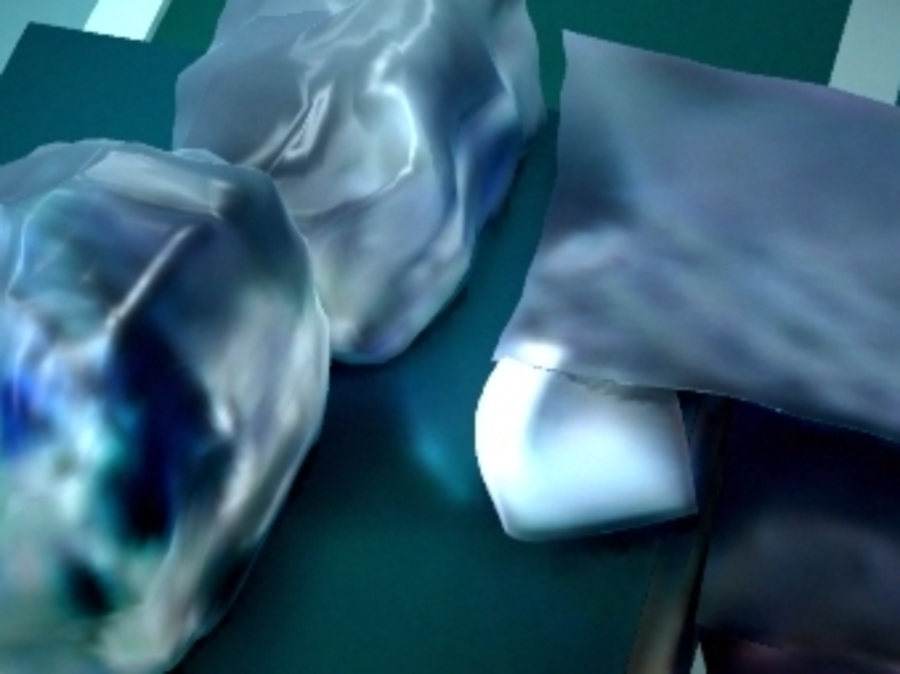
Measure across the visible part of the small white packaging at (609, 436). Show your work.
Real size ~ 8.8 cm
Opposite edges: (477, 458), (684, 425)
Size in the image = sqrt((684 - 477)**2 + (458 - 425)**2) = 210 px
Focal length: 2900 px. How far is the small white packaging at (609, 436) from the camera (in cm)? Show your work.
Distance = focal length * real size / size in the image = 2900 * 8.8 / 210 = 121.5 cm
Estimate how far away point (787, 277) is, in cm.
116.8
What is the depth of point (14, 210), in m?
1.145
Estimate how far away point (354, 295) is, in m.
1.228
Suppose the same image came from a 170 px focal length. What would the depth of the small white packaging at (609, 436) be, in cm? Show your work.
Distance = focal length * real size / size in the image = 170 * 8.8 / 210 = 7.1 cm
